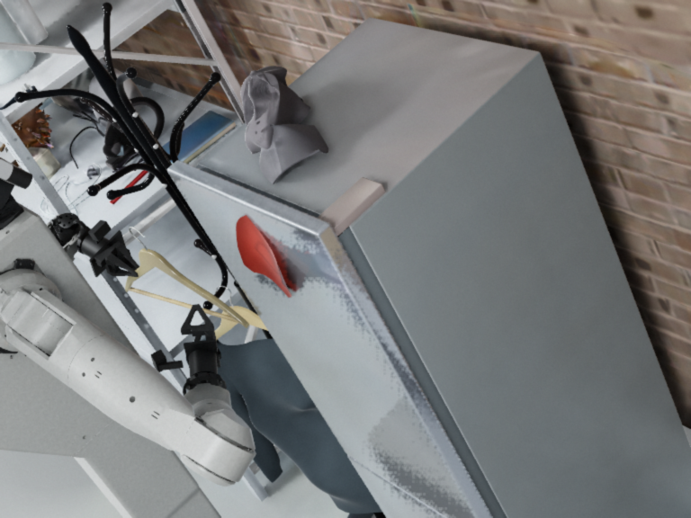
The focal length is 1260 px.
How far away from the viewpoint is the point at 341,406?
2.661m

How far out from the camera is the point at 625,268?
8.836 ft

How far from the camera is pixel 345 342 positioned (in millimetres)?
2326

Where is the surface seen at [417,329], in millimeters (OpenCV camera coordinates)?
(129, 126, 2248)

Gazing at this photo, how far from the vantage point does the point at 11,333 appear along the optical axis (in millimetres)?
2254

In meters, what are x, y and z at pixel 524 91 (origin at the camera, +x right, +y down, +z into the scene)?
(0.317, -0.298, 2.248)

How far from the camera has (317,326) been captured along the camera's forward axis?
2394 millimetres

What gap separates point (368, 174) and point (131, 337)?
169.6 cm

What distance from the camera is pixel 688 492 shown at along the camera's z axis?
9.627 feet

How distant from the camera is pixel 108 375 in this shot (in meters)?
2.140

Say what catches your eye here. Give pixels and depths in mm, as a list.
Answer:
- grey cloth cap (283,112): 2325 mm
- empty light wooden hanger (144,255): 2762 mm
- black coat rack (148,154): 2720 mm
- red curved sheet (254,245): 2305 mm

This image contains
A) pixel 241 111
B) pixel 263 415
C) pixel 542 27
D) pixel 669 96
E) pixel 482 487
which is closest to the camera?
pixel 669 96

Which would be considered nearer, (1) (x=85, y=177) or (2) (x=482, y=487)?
(2) (x=482, y=487)

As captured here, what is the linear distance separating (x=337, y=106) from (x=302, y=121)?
0.240 feet

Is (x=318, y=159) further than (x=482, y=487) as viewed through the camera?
No

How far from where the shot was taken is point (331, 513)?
3.715 metres

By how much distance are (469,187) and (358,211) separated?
243mm

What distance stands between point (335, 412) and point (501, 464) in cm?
41.3
